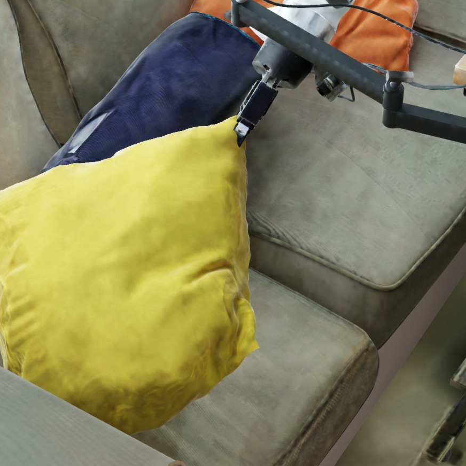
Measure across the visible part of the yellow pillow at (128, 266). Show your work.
Physical size ≈ 37.5 cm
Endpoints: (99, 161), (171, 419)
Size in the image = √((171 - 99)² + (419 - 161)²) = 268 px
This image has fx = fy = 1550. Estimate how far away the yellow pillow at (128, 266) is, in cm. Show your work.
Depth = focal length × physical size / size in the image = 1550 × 37.5 / 268 = 216.9 cm
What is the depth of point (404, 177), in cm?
253.8
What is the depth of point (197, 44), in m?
2.478
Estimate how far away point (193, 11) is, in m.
2.633
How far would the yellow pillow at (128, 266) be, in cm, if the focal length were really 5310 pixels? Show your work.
Depth = focal length × physical size / size in the image = 5310 × 37.5 / 268 = 743.0 cm
